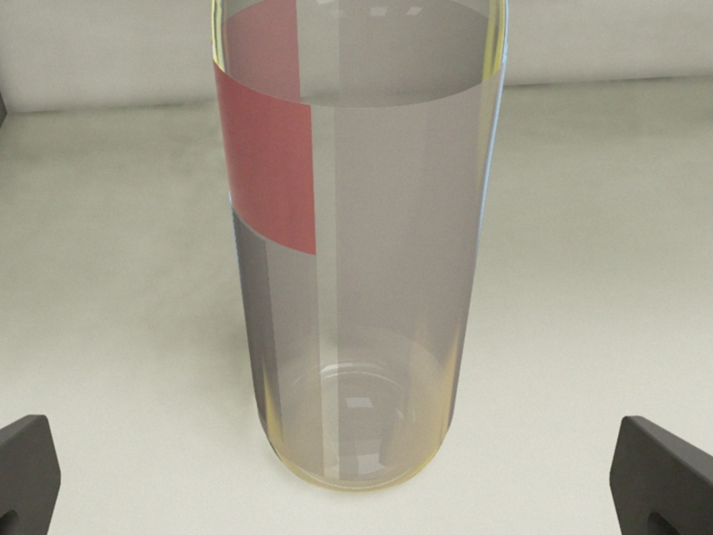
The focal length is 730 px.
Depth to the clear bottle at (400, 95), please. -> roughly 116 mm
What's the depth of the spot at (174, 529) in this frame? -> roughly 187 mm
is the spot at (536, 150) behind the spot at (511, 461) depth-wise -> yes
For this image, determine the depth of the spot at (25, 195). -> roughly 302 mm
